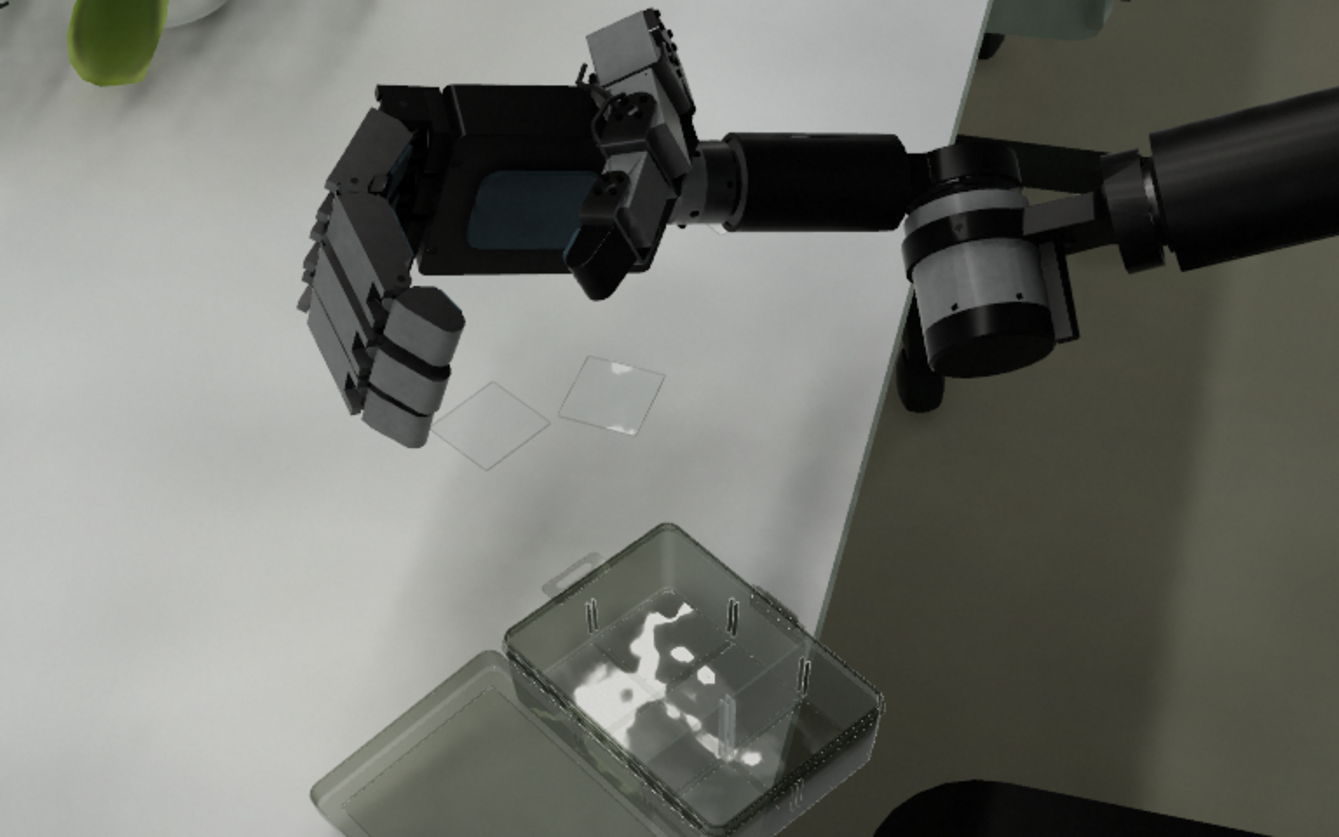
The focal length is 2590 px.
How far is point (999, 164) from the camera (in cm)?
131.8
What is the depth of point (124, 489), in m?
1.424
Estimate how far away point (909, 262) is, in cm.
132.0
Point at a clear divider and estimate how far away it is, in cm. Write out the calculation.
Pixel: (586, 401)
Edges: (572, 386), (652, 406)
Size in the image = sqrt((652 - 572)^2 + (406 - 386)^2) = 82 px
Real size ≈ 4.8 cm
Distance = focal length * real size / size in the image = 2590 * 4.8 / 82 = 151.6 cm
